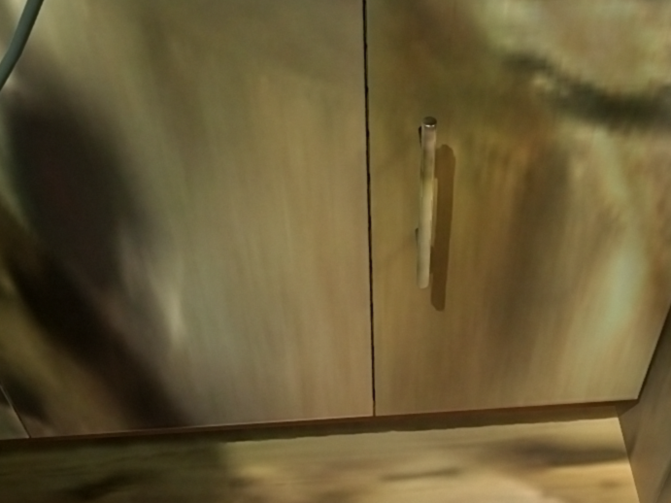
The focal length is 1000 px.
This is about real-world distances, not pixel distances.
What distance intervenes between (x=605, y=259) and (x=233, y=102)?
0.41 metres

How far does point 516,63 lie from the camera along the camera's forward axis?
2.561 feet

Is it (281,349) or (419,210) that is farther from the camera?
(281,349)

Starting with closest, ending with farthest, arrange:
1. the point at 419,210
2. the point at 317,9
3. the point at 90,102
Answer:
the point at 317,9 → the point at 90,102 → the point at 419,210

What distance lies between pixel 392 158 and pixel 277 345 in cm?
29.2

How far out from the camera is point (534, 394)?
1158mm

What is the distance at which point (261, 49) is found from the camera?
2.494ft

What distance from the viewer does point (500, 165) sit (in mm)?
866

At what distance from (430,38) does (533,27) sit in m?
0.08

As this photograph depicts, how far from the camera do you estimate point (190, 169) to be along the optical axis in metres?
0.85

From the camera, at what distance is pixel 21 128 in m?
0.81

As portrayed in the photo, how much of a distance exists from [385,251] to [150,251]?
0.22 meters

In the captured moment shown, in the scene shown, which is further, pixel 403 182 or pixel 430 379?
pixel 430 379

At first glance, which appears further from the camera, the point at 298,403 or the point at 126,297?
the point at 298,403

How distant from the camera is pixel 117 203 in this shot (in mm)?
883

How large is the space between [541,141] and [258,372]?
0.42 metres

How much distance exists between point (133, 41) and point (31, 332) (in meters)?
0.39

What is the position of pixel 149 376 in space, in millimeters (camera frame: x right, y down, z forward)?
(-202, 135, 1093)

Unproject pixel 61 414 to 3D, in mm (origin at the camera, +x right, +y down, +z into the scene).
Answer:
(-310, 184, 1143)

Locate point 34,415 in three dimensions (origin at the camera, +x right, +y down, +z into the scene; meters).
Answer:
(-0.340, 0.185, 1.142)

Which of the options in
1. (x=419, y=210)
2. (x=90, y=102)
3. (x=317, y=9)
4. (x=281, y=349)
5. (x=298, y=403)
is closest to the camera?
(x=317, y=9)

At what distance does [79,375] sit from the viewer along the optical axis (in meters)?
1.08

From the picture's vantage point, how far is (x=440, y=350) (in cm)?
107.9
